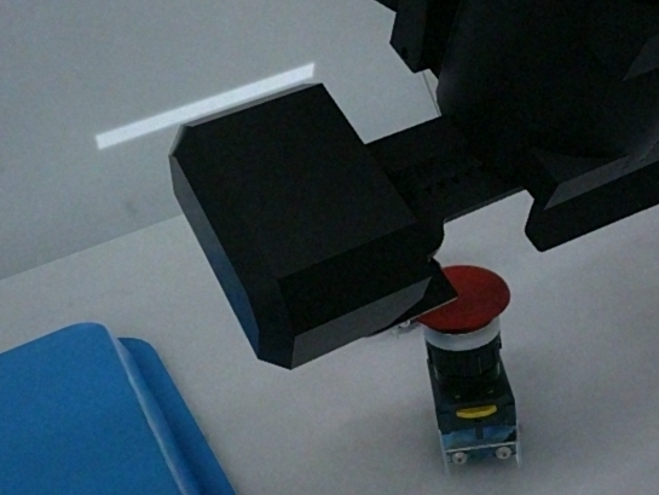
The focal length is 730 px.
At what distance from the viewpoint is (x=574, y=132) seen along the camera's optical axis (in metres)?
0.158

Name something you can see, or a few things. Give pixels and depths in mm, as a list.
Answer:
- red button (477, 398): 284 mm

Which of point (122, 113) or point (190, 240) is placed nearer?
point (190, 240)

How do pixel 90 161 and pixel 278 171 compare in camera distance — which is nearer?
pixel 278 171

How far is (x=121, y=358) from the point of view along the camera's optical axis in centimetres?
37.1

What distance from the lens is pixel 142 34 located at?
60.6 cm

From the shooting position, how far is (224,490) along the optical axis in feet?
1.033

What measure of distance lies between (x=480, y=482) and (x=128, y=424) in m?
0.151

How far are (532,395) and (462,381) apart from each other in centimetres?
6.7

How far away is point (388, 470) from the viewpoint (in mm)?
314

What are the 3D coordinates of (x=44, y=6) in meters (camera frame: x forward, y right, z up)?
(0.583, -0.232, 0.196)

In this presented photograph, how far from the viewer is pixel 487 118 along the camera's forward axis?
167mm

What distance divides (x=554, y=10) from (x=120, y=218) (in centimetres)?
50.6

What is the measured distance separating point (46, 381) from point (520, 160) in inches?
11.05

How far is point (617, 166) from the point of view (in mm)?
168

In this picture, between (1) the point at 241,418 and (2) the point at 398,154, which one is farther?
(1) the point at 241,418

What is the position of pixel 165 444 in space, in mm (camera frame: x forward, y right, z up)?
(314, -71, -85)

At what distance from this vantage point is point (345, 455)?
1.069 ft
